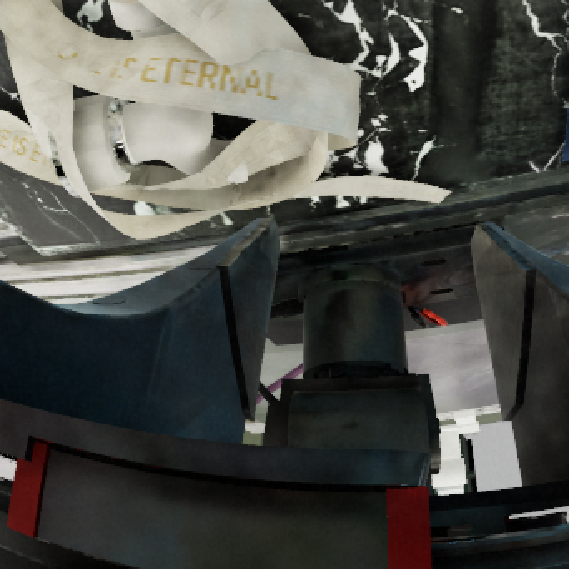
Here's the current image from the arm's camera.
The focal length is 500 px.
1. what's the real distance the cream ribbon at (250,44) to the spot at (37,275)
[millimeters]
313mm or so.
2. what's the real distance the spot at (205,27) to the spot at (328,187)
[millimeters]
113mm or so.
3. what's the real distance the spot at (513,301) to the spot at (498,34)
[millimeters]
111mm or so.
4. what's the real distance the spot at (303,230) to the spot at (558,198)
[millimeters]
151mm or so.
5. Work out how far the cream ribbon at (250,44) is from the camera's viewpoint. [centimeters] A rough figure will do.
Roughly 14cm.
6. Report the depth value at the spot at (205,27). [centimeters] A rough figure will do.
Somewhere near 13cm.
